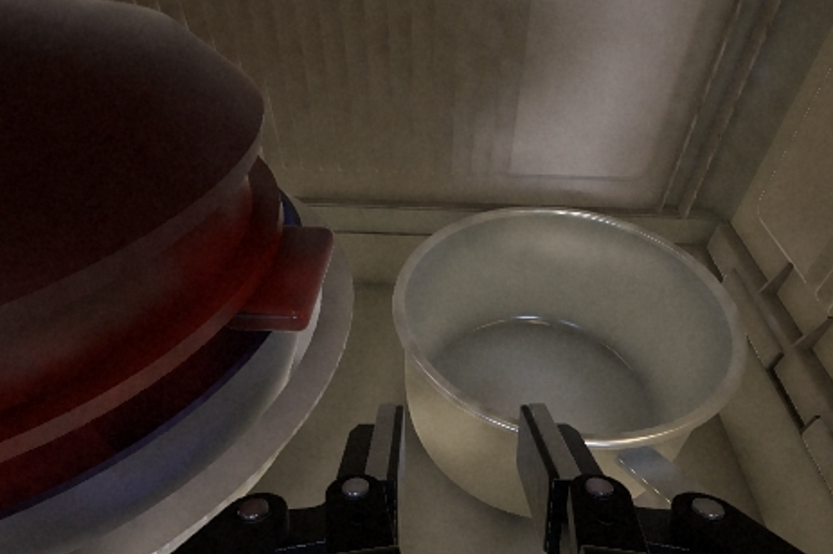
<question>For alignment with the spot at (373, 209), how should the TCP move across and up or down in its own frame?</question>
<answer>Left by 4.3 cm, then up by 5.2 cm</answer>
